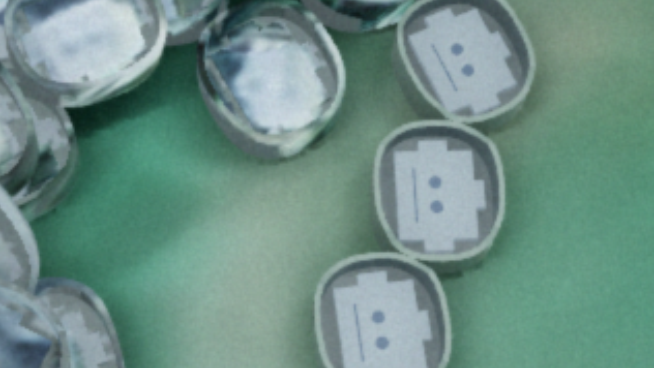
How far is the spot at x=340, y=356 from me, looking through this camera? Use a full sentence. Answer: The camera depth at the spot at x=340, y=356 is 343 millimeters.
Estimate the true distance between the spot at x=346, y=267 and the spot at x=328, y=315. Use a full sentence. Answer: The estimated distance from the spot at x=328, y=315 to the spot at x=346, y=267 is 10 millimeters.
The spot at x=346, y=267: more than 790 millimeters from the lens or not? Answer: no
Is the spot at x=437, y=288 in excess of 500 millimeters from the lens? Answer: no
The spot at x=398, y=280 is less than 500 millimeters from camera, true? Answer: yes
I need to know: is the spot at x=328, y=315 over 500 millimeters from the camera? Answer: no
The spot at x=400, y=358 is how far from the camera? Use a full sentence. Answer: The range from the camera to the spot at x=400, y=358 is 341 millimeters.
